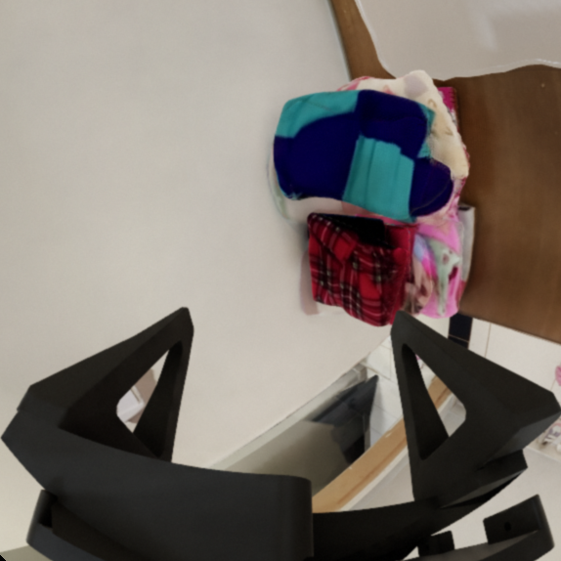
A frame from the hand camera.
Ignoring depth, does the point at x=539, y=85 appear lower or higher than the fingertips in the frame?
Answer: higher
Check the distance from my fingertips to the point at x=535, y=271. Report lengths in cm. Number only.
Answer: 38.4
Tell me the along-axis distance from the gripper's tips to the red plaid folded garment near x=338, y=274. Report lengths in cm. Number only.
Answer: 22.1
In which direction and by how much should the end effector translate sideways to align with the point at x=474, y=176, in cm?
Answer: right 25.5
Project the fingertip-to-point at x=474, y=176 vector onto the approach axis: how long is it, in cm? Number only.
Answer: 26.0
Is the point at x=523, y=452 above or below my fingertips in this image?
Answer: below
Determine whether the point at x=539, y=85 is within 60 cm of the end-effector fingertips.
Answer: yes
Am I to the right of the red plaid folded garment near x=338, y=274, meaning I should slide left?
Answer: no
